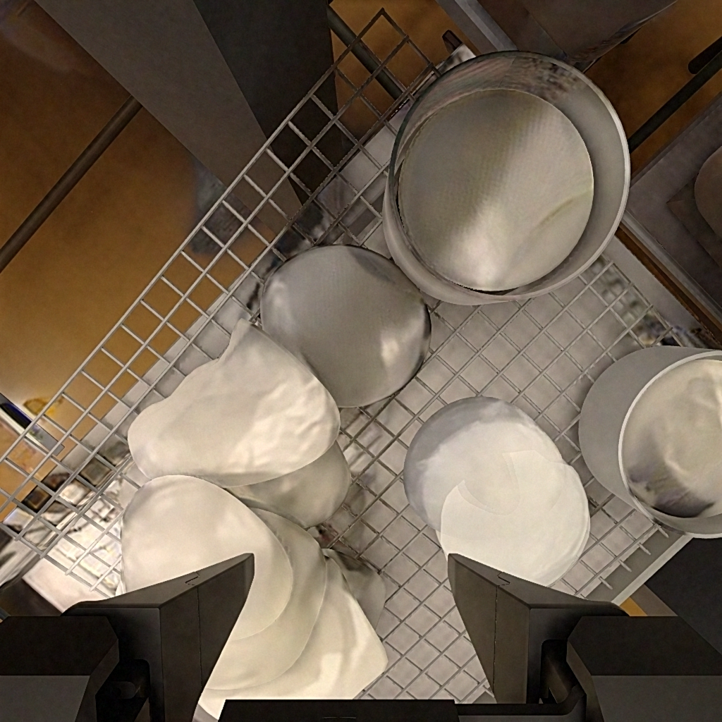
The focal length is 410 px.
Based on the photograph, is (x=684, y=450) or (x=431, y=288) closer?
(x=431, y=288)

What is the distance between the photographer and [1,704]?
8.7 cm

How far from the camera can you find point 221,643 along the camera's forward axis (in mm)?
148

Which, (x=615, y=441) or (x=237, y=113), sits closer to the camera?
(x=615, y=441)

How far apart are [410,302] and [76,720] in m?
0.274

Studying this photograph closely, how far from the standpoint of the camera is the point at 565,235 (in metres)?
0.259

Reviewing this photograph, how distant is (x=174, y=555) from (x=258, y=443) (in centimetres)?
9.9

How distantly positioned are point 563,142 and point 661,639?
0.848ft

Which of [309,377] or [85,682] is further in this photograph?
[309,377]

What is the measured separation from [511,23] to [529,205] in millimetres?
246

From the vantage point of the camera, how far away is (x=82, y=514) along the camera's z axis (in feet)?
1.128

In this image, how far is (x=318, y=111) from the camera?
48.2 cm

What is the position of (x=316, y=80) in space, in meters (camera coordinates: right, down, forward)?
(-0.047, -0.296, 0.435)

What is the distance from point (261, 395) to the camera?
29.0 cm

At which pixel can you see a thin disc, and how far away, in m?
[516, 539], 0.348 m

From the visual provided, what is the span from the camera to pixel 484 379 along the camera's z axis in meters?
0.371

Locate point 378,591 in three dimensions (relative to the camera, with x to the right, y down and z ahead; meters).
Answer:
(0.015, 0.196, 0.352)

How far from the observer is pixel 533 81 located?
24.9 centimetres
